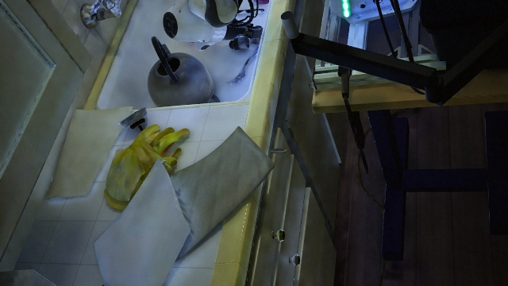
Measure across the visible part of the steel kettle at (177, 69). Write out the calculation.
Real size: about 16.7 cm
Edge pixels: (149, 72), (205, 67)
Size in pixels = sqrt((205 - 149)^2 + (72 - 67)^2) = 56 px
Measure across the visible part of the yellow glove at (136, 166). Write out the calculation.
Real size: about 25.1 cm
Edge pixels: (104, 191), (187, 129)
Size in pixels = sqrt((187 - 104)^2 + (191 - 129)^2) = 104 px
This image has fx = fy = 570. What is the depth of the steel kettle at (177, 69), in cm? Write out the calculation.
Depth = focal length * real size / size in pixels = 570 * 16.7 / 56 = 170.0 cm
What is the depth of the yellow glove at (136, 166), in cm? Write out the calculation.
Depth = focal length * real size / size in pixels = 570 * 25.1 / 104 = 137.6 cm
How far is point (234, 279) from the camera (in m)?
1.12
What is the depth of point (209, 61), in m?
1.82
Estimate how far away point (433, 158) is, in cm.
221.1
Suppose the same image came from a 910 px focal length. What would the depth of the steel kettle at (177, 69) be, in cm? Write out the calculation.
Depth = focal length * real size / size in pixels = 910 * 16.7 / 56 = 271.4 cm
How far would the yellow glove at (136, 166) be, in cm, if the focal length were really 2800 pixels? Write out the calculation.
Depth = focal length * real size / size in pixels = 2800 * 25.1 / 104 = 675.8 cm
